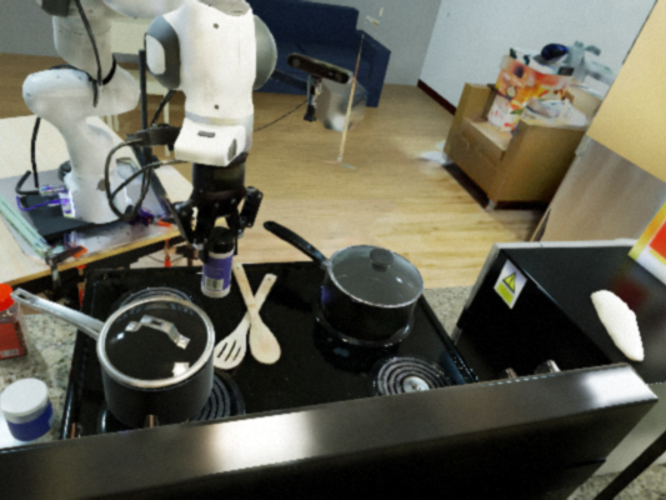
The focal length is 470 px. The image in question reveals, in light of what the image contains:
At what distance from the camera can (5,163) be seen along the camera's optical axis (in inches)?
58.05

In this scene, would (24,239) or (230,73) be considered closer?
(230,73)

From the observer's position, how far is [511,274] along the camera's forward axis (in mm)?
909

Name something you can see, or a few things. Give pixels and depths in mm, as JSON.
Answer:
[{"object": "wooden spoon", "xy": [268, 351], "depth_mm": 904}, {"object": "purple bottle", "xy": [215, 280], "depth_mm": 711}, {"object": "black saucepan", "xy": [397, 319], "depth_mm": 969}, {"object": "glass lid", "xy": [145, 356], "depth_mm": 696}]

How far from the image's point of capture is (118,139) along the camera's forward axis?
1740mm

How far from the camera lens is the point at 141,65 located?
4.654 ft

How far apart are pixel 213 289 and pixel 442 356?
528 mm

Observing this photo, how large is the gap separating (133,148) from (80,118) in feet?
1.845

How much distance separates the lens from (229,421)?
46.5 cm

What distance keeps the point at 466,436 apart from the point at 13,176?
1.493 metres

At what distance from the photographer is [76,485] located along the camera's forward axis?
0.393 metres

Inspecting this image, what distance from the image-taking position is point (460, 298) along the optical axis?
1259mm

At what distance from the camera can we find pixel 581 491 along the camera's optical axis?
2.847ft

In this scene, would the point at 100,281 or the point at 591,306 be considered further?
the point at 100,281

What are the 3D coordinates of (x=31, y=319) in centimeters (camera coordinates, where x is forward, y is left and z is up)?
(94.0, 62.5, -14.4)

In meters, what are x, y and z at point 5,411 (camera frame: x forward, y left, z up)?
(0.694, 0.503, -0.249)

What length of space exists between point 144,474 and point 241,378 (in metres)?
0.447

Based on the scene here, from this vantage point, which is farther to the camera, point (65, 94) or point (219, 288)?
point (65, 94)
